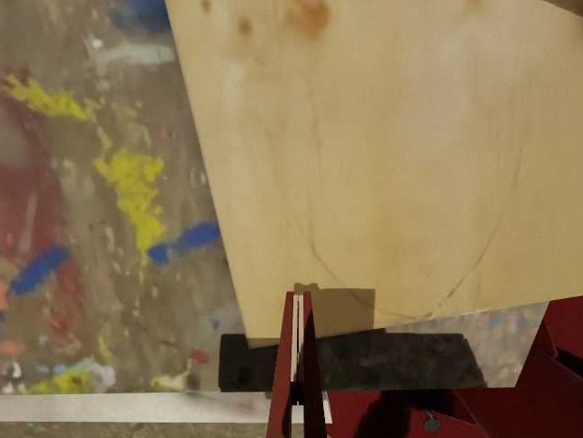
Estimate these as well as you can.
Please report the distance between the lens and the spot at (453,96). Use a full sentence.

From the viewpoint of this photo, the spot at (453,96) is 108 mm away.

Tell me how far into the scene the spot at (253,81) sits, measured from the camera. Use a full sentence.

The z-distance from the camera to the spot at (253,81) is 111 mm.

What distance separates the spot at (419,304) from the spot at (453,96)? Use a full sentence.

From the spot at (419,304) to the spot at (453,96) it is 109 mm.

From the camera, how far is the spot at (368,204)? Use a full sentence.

Relative to the camera, the spot at (368,204) sits at a depth of 118 mm.

